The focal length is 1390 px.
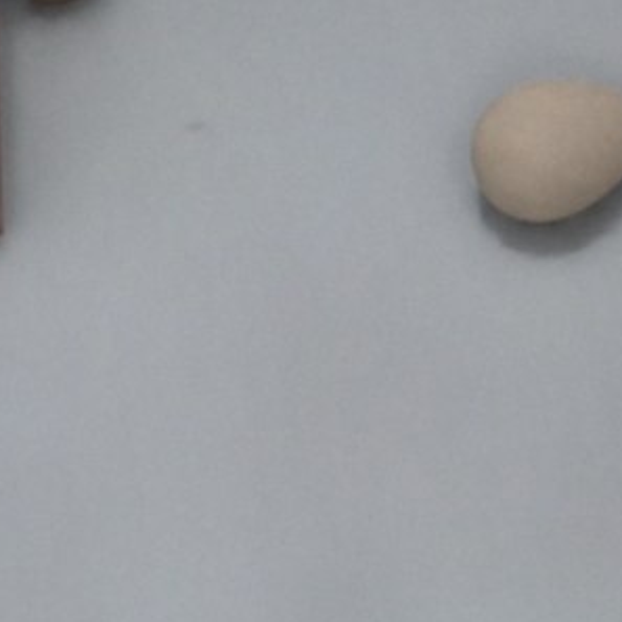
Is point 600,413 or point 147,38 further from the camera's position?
point 147,38

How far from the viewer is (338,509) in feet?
1.181

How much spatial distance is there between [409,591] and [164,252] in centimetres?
12.6

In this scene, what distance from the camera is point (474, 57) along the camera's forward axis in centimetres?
43.6

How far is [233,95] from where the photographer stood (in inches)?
17.19

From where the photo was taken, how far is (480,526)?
354 millimetres

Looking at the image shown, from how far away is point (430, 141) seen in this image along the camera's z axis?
16.54 inches

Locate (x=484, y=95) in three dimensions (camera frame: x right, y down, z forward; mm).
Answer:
(54, -67, 428)

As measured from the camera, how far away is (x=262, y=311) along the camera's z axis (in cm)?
39.4

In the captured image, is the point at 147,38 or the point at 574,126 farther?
the point at 147,38

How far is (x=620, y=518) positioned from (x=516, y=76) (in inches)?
5.90

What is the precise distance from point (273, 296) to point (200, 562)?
0.265ft

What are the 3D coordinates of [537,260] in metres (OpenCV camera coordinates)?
(0.065, -0.014, 0.394)

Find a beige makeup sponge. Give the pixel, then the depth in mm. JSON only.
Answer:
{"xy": [514, 139], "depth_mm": 373}

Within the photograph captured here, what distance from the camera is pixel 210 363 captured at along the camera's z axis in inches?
15.21

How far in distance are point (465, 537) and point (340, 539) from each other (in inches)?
1.26

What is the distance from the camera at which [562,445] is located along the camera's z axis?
364 mm

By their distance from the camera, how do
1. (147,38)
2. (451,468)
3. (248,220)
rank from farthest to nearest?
(147,38) → (248,220) → (451,468)
